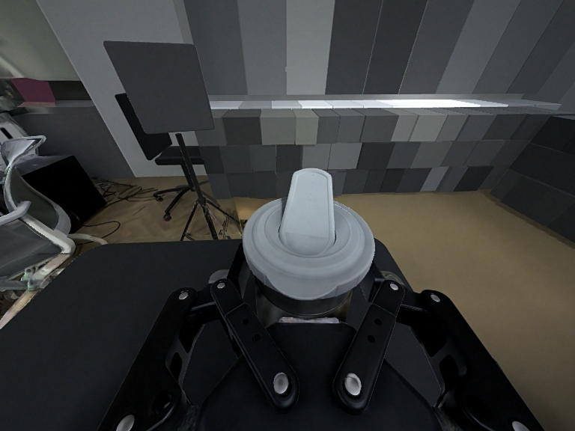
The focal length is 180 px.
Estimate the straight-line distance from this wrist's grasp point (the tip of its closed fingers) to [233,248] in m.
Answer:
0.29

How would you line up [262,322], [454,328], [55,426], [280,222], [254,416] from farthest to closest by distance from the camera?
[55,426], [262,322], [280,222], [454,328], [254,416]

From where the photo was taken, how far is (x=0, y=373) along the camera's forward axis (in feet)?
0.81

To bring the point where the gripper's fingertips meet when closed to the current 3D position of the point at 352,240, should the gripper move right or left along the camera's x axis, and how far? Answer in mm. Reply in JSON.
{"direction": "right", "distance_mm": 28}

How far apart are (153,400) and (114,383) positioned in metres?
0.29

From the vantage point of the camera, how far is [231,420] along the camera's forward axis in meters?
0.06

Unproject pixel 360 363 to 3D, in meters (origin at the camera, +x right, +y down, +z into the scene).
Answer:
(0.027, 0.055, 0.069)

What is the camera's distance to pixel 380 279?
0.11 metres

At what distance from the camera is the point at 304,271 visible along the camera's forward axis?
9.6cm

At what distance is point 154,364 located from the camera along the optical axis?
72mm

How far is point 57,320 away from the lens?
297 millimetres

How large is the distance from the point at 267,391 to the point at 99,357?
0.35 meters

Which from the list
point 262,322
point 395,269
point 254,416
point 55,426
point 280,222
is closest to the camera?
point 254,416

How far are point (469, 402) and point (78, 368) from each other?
419 millimetres

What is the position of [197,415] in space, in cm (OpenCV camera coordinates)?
(-3.1, 6.9, 6.3)

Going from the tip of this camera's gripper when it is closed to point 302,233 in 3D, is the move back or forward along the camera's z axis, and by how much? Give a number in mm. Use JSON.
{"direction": "back", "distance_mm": 43}

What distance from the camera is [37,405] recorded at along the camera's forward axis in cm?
22.2

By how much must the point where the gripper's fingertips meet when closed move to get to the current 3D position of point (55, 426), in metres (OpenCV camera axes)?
(-0.277, 0.217, 0.049)

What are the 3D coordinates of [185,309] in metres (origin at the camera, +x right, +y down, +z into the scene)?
(-0.051, 0.047, 0.092)

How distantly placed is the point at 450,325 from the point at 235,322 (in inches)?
3.88

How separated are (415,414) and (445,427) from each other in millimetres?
13

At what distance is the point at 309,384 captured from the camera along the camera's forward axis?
0.07 meters

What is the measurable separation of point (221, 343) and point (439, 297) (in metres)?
0.29

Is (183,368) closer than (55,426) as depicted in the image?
Yes

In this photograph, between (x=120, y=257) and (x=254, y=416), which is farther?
(x=120, y=257)

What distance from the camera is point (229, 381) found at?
0.07 metres

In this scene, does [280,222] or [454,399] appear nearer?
[454,399]
